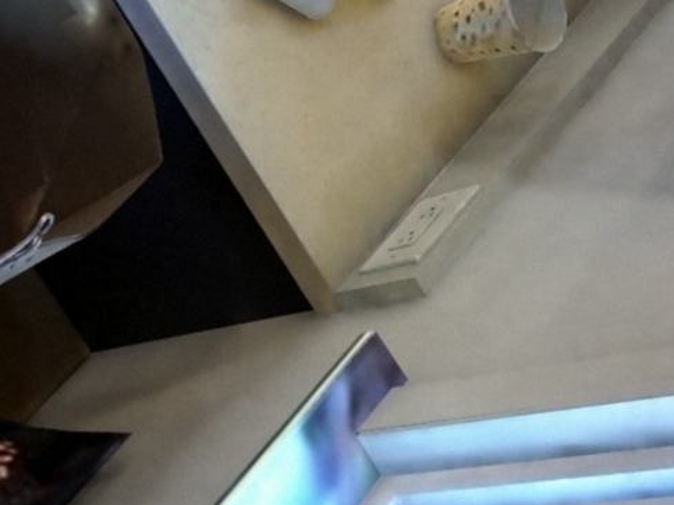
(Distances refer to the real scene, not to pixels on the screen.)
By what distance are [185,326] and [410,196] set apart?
0.901 ft

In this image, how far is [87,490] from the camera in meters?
1.83

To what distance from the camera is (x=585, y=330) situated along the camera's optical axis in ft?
5.12

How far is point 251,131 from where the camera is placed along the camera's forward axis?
1.82 meters

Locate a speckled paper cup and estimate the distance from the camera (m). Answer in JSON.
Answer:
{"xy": [507, 3], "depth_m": 1.925}

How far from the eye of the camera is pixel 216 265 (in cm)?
195.5

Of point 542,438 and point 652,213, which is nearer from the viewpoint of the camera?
point 542,438

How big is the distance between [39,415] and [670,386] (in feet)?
2.87

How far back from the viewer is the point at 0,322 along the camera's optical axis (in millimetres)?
2082

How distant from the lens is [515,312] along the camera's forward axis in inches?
65.38

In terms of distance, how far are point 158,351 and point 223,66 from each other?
14.90 inches

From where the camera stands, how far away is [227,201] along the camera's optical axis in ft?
6.20

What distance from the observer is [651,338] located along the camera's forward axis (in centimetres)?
149.0

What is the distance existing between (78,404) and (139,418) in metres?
0.15

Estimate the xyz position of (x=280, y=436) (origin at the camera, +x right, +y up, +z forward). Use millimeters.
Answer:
(-44, -143, 1564)

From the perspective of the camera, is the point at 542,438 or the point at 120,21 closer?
the point at 542,438

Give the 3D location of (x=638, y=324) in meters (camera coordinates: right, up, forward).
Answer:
(0.227, -0.054, 1.520)
